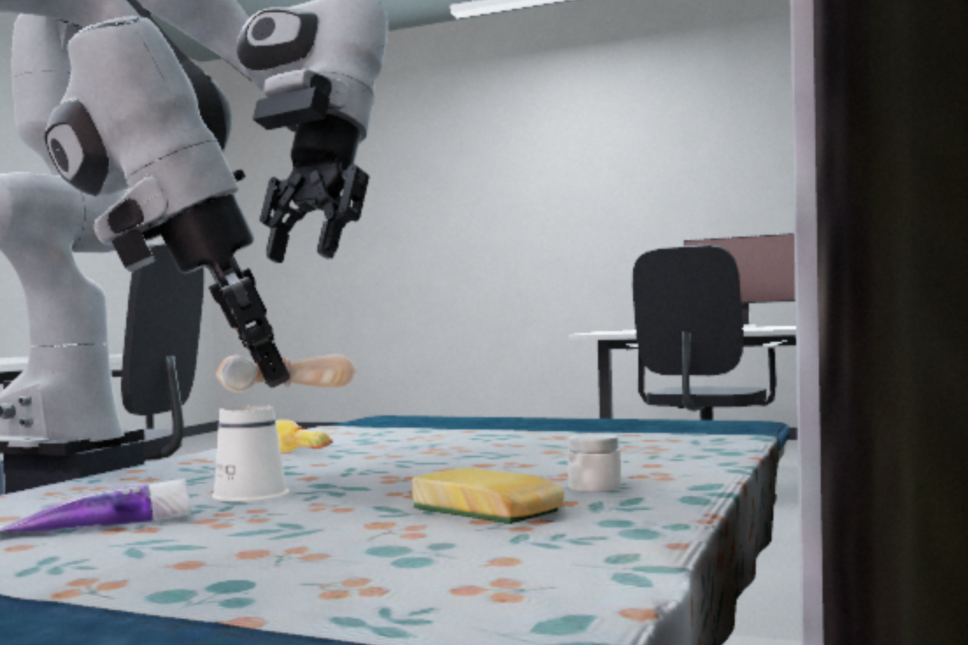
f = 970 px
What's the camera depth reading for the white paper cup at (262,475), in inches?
36.7

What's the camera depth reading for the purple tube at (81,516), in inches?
32.0

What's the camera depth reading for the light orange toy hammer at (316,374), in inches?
35.2

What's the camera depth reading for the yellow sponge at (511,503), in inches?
30.6

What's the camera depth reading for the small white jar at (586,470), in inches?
35.8

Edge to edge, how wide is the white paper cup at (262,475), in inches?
2.4

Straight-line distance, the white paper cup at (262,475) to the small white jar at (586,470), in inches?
12.2

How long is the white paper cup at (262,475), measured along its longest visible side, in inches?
3.5

